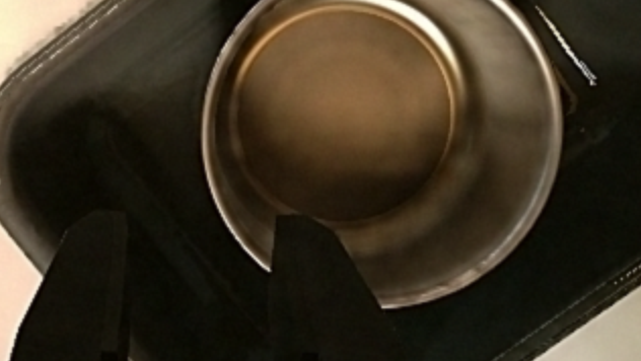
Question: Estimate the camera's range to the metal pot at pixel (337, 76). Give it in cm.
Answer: 28.2 centimetres

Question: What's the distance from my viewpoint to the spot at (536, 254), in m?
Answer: 0.277 metres

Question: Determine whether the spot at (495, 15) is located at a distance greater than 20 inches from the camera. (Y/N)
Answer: N

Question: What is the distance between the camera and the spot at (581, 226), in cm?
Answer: 27.6 centimetres

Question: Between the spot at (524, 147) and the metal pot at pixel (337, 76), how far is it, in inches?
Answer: 2.9 inches

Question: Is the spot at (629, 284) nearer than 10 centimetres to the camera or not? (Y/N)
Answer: N

